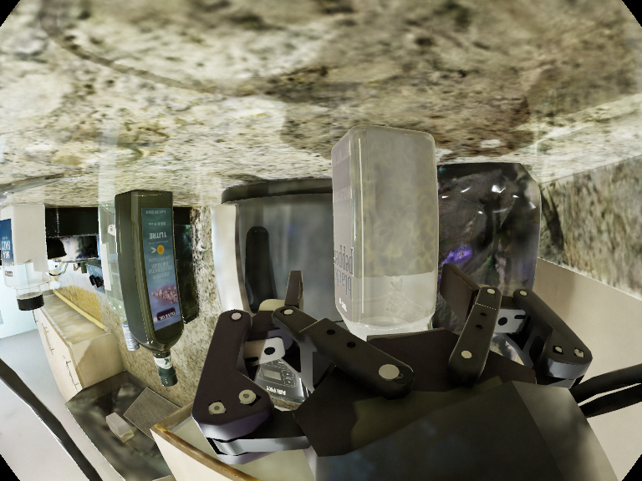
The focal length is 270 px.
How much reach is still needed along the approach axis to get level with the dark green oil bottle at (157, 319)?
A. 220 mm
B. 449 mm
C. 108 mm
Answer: C.
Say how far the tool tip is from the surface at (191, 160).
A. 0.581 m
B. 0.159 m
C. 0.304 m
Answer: B.
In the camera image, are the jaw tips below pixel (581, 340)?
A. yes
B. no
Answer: B.
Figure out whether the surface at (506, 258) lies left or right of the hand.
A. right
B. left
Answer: A.
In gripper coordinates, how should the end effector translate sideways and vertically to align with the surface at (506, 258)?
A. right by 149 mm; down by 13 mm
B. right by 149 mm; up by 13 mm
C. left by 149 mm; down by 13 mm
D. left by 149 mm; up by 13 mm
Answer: A.
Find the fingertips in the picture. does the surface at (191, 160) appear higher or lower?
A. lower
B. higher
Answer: B.
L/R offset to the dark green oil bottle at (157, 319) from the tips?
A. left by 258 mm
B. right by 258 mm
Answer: A.
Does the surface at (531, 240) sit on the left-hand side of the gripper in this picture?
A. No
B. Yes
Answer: A.
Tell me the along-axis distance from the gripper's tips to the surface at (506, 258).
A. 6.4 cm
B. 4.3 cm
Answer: B.
